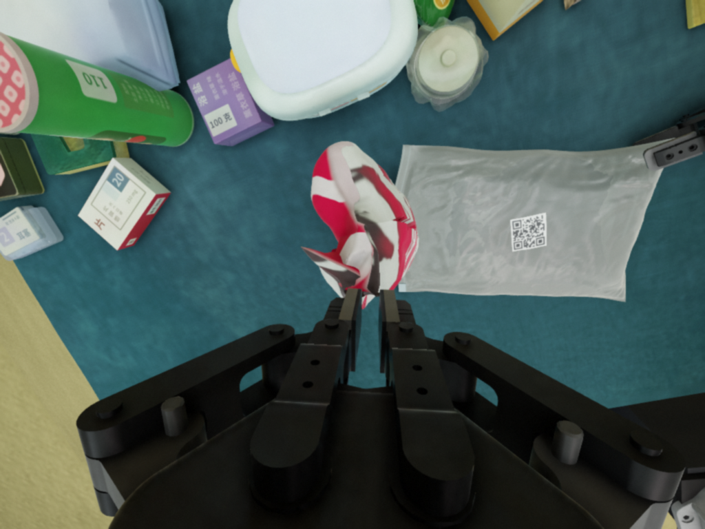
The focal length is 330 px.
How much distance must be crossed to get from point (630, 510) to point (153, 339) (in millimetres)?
608

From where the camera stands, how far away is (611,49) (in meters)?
0.347

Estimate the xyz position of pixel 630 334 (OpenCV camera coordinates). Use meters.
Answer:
(0.369, 0.093, 0.432)

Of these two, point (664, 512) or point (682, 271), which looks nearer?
point (664, 512)

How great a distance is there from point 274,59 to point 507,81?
0.259m

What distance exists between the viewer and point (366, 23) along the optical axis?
26.1 cm

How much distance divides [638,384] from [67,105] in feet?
2.350

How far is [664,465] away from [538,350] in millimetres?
449

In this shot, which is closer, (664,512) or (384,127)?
(664,512)

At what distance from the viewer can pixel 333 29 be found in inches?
10.43

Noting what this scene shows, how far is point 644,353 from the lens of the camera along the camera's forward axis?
43.7cm

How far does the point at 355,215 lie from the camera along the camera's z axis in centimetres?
18.7

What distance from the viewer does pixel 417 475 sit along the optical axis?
5.2cm

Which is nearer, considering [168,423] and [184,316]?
[168,423]

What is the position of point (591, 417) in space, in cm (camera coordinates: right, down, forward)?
(5.4, 3.4, 7.3)

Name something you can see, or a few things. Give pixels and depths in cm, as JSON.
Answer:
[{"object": "translucent plastic bag", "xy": [578, 227], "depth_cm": 34.8}, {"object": "green chip can", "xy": [102, 101], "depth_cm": 29.1}, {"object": "small pale blue container", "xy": [25, 240], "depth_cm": 47.9}]

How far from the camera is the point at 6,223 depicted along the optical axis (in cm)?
47.5

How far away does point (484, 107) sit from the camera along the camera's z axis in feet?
1.238
